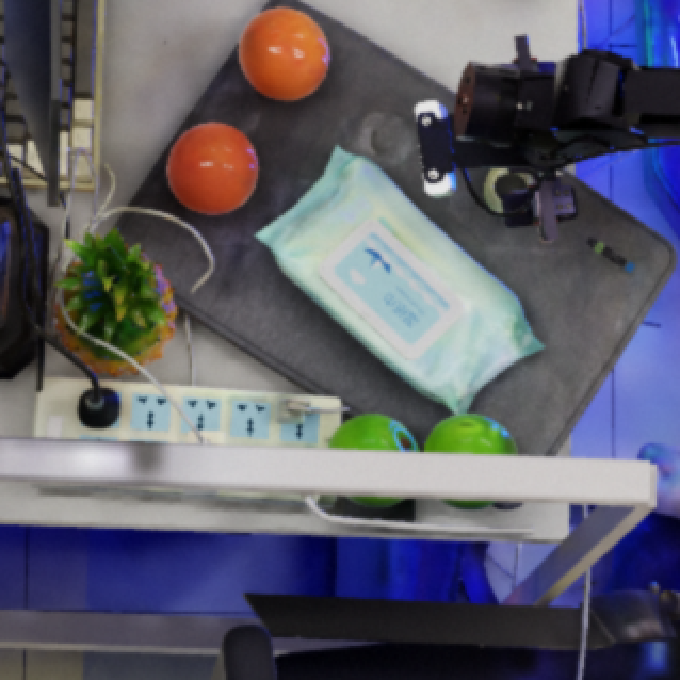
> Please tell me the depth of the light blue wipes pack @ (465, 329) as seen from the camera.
The camera is separated from the light blue wipes pack @ (465, 329) by 10.8 feet.
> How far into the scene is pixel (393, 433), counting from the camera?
Pixel (393, 433) appears at a camera distance of 10.6 feet.
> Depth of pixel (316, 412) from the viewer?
Pixel (316, 412) has a depth from the camera of 10.8 feet.
